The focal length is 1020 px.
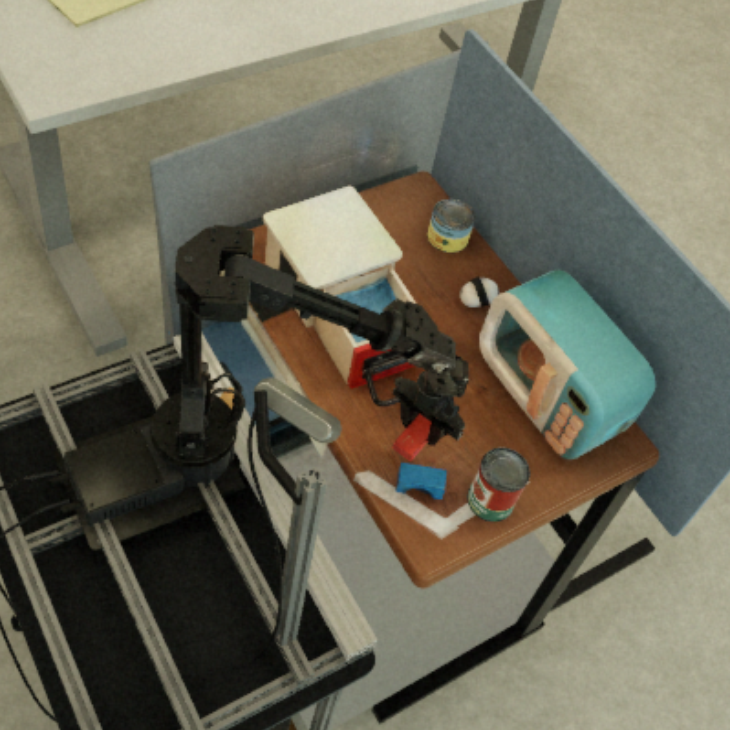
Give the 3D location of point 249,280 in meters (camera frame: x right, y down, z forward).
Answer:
(-0.113, -0.083, 0.991)

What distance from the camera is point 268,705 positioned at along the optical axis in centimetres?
115.2

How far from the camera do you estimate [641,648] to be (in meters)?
1.929

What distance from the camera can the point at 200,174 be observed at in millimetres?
1445

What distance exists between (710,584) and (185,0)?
58.27 inches

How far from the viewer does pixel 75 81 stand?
5.178 ft

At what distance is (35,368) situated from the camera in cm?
211.3

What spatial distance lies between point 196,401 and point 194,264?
0.743 ft

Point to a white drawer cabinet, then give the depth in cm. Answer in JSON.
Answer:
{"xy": [343, 235], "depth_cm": 140.6}

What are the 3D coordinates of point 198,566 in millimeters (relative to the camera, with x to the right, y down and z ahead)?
(-200, 241, 1241)

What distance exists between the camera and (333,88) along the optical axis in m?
2.738

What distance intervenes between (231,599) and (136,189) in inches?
57.27

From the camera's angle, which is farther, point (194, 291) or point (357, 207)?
point (357, 207)

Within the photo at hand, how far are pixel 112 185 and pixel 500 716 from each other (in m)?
1.478

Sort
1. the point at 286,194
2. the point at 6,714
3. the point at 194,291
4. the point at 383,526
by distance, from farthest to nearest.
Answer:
the point at 6,714, the point at 286,194, the point at 383,526, the point at 194,291

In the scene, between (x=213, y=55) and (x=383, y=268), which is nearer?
(x=383, y=268)

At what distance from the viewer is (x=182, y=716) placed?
1103 mm

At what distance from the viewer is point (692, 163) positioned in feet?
8.997
